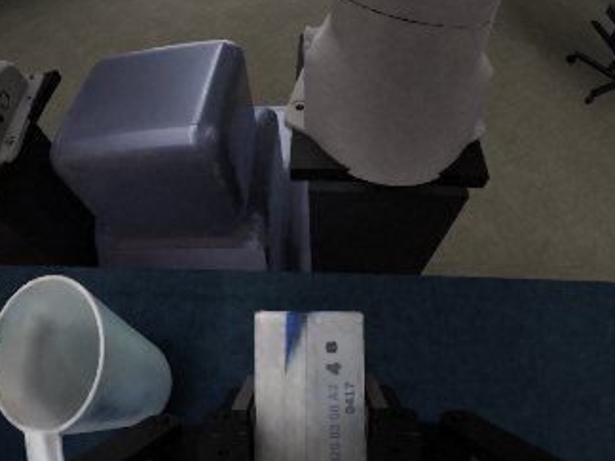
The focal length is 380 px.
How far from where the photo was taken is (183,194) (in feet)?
1.28

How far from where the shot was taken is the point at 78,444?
0.21m

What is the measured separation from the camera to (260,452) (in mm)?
109

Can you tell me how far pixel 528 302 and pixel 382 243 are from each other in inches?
6.72

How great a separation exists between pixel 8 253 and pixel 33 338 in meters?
0.37

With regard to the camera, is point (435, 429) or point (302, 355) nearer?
point (435, 429)

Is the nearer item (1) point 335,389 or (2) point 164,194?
(1) point 335,389

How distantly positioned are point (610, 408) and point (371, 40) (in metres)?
0.33

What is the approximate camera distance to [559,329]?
9.76 inches

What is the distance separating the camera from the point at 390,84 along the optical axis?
0.755 ft

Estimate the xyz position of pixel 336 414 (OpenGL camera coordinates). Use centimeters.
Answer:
(1.0, -6.1, -11.5)

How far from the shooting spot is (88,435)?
0.22 meters

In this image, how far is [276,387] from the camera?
0.12 metres

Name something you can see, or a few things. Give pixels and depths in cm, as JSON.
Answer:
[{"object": "white cup", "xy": [61, 370], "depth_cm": 19.6}]

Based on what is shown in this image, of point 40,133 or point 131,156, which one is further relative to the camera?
point 40,133

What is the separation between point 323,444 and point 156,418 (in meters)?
0.06

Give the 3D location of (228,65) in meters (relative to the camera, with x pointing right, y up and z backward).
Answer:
(-0.085, 0.180, -0.381)

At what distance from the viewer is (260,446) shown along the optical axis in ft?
0.36
